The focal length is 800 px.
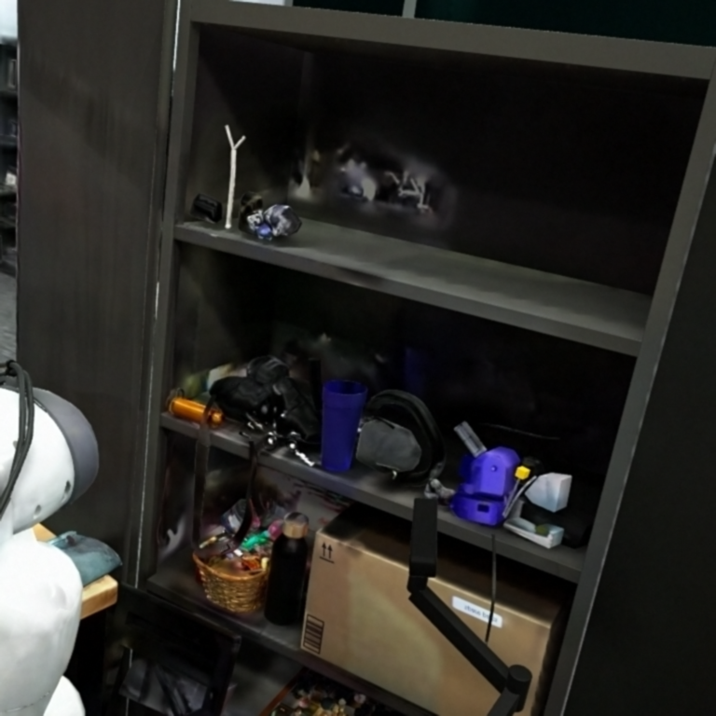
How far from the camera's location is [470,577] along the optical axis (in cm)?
142.5

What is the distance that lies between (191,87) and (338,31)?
0.320 metres

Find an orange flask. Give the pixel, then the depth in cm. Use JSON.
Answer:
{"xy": [192, 412], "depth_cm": 157.8}

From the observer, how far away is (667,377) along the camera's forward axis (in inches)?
44.95

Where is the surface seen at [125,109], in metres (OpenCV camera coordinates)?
(-0.435, -0.465, 1.489)

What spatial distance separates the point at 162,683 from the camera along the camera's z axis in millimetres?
1562

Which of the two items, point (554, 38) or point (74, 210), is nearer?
point (554, 38)

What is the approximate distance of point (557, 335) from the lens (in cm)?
120.8

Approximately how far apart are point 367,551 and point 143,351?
583 millimetres

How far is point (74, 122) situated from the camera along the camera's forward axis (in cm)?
156.1

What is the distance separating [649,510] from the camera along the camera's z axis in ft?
3.873

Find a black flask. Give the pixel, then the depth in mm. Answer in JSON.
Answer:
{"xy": [286, 544], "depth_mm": 1582}

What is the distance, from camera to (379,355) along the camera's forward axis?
1.833 meters

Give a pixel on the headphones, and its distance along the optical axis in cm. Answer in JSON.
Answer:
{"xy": [393, 449], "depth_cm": 139.5}

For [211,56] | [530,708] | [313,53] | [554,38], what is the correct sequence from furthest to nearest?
1. [313,53]
2. [211,56]
3. [530,708]
4. [554,38]

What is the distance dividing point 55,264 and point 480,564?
3.456ft

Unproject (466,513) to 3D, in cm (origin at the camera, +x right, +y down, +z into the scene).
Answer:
(18.6, 26.6, 136.4)

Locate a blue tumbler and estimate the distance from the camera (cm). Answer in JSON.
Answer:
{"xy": [335, 437], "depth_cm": 145.0}

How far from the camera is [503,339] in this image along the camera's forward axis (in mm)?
1690

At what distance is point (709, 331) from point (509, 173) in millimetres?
649
